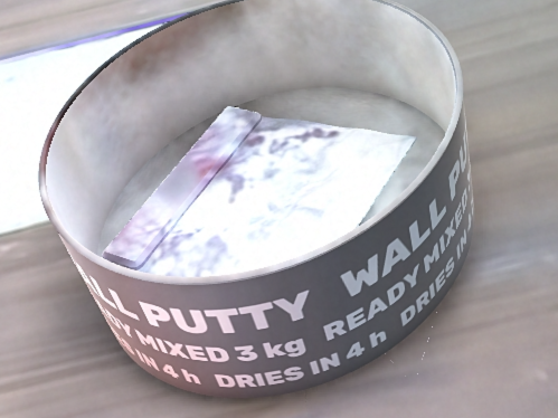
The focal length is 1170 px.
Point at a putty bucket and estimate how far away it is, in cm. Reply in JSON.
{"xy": [123, 123], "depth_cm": 53.6}
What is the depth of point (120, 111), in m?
0.533
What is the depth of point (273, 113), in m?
0.569
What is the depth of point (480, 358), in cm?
45.3
